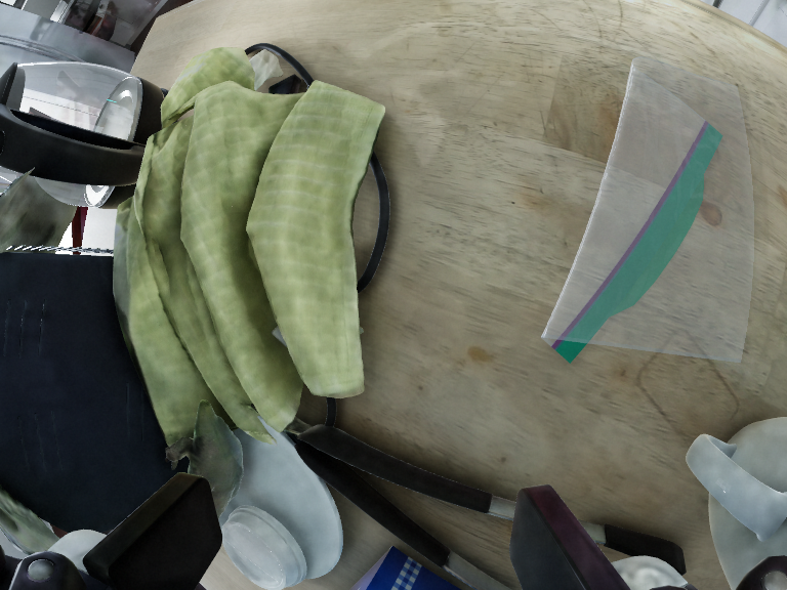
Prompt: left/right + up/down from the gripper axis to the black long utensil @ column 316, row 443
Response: 40 millimetres left, 50 millimetres down

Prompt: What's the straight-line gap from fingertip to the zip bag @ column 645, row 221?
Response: 178 millimetres

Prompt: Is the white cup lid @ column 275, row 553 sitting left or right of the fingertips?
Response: Left

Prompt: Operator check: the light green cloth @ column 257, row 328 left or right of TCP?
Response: Left

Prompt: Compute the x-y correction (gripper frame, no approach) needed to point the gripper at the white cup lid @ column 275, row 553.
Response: 84 millimetres left, 159 millimetres down

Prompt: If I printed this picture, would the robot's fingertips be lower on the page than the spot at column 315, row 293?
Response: Yes

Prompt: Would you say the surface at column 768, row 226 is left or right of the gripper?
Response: Right

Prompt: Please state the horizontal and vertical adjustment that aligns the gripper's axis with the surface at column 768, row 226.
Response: 222 millimetres right, 86 millimetres up

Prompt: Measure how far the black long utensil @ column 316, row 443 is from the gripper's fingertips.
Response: 143 millimetres

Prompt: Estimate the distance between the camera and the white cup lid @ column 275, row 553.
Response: 211 millimetres

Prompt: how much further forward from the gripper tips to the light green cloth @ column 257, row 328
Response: 133 millimetres

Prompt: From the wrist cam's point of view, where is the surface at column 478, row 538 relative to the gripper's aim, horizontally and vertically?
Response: 63 millimetres right, 117 millimetres down

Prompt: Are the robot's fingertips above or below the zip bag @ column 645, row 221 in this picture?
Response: Below

